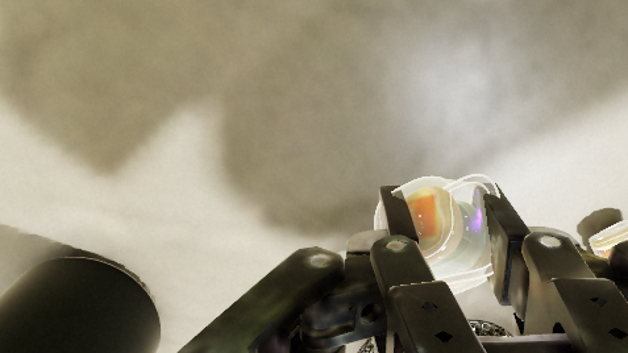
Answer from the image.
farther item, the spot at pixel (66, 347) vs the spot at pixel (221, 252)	the spot at pixel (221, 252)
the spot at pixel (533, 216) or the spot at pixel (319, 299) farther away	the spot at pixel (533, 216)
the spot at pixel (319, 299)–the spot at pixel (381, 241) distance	0.9 in
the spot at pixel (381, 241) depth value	5.0 in
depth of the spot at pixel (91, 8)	10.2 in
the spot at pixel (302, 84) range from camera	10.5 in
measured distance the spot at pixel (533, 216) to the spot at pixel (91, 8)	10.0 in
